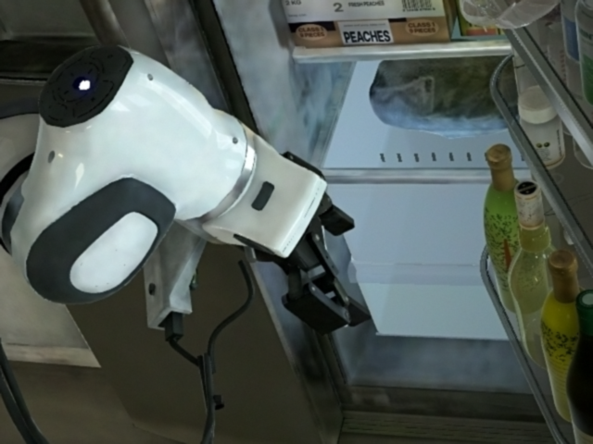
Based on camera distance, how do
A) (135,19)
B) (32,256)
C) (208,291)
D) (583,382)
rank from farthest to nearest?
(208,291) → (135,19) → (583,382) → (32,256)

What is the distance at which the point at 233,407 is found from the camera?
2.133 metres

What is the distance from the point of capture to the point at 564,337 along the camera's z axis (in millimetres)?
1331

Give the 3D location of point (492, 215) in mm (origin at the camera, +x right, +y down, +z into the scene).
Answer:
(232, -7, 1463)

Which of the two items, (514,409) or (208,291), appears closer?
(208,291)

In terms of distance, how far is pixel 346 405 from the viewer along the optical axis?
2.243m

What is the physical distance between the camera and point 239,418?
2.155m

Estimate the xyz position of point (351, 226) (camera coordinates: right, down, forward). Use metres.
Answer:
(0.048, 0.004, 1.084)

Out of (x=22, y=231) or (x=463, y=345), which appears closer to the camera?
(x=22, y=231)

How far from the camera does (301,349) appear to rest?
6.647 feet

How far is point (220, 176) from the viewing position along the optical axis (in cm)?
87.4

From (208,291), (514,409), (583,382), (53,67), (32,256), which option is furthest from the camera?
(514,409)

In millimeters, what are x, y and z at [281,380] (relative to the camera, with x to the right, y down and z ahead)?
(-25, 262, 2040)

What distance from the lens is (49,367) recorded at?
2575 mm

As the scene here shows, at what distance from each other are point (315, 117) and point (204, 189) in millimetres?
1102

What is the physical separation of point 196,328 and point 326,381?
293 millimetres

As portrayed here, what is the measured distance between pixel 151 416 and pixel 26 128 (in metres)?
1.440

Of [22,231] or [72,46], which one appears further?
[72,46]

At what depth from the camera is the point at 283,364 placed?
2.007 metres

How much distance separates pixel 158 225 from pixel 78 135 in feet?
0.290

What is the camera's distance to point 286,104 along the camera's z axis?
1.834m

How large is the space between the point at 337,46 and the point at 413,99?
14.2 centimetres

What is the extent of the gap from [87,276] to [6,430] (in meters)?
1.738
